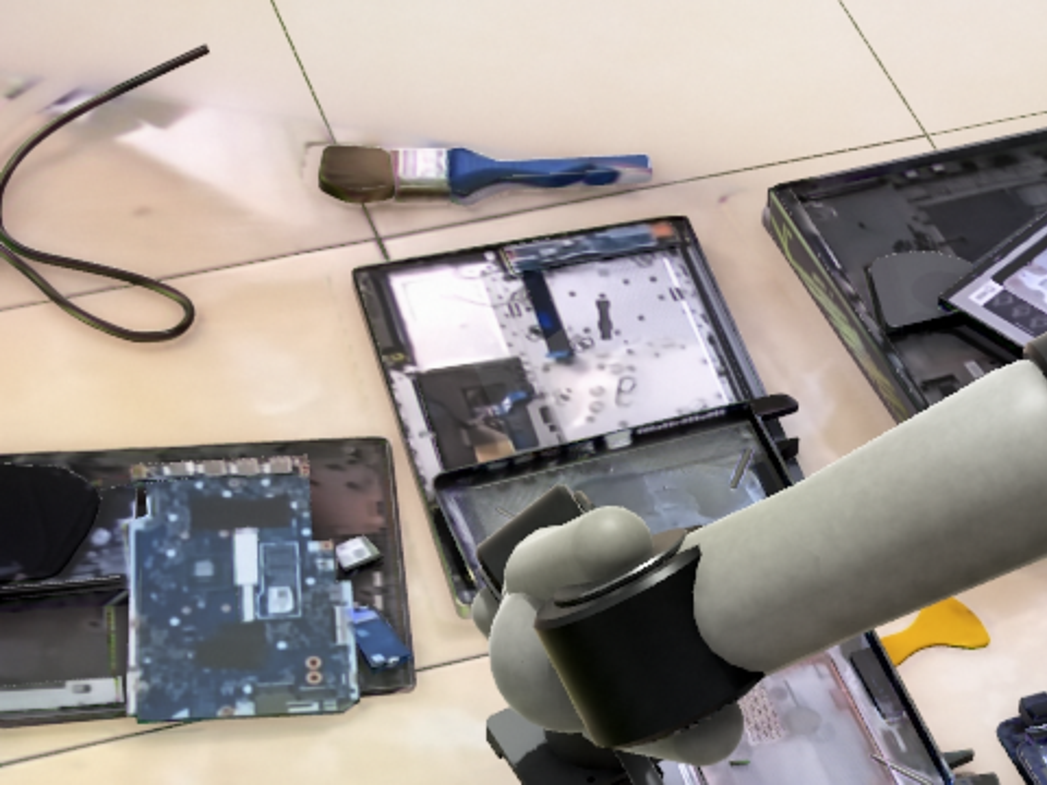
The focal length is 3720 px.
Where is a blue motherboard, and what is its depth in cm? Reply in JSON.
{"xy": [238, 570], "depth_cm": 222.1}
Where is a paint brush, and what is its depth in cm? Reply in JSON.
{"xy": [376, 184], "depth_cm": 251.6}
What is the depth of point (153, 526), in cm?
224.1
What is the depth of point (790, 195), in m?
2.478
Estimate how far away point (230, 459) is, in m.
2.314
